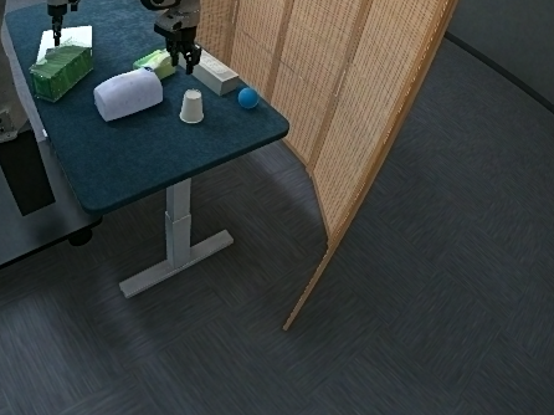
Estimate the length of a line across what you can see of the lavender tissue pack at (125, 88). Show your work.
Physical size ≈ 12.7 cm
Edge pixels: (121, 74), (134, 113)
Size in the image = √((134 - 121)² + (113 - 74)²) = 41 px
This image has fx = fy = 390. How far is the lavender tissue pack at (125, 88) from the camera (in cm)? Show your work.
Distance from the camera = focal length × physical size / size in the image = 390 × 12.7 / 41 = 120.8 cm
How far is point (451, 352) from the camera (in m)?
1.528
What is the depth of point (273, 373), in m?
1.385
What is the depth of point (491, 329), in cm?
162.9
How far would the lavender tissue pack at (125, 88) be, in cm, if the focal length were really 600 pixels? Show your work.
Distance from the camera = focal length × physical size / size in the image = 600 × 12.7 / 41 = 185.9 cm
